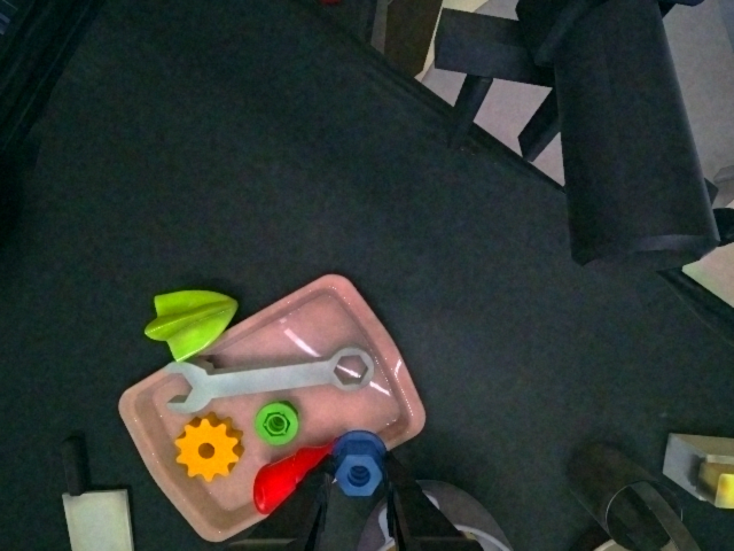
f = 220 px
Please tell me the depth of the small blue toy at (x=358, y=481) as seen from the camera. The camera is 12.6 cm from the small blue toy at (x=358, y=481).
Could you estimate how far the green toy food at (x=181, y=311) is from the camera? Estimated at 16.0 cm.
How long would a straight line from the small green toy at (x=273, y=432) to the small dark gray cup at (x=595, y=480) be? Somewhere around 25.4 cm.
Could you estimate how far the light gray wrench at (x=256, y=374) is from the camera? The light gray wrench at (x=256, y=374) sits about 17.0 cm away.
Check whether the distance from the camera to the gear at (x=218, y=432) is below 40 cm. yes
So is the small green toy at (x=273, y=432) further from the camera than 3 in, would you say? yes
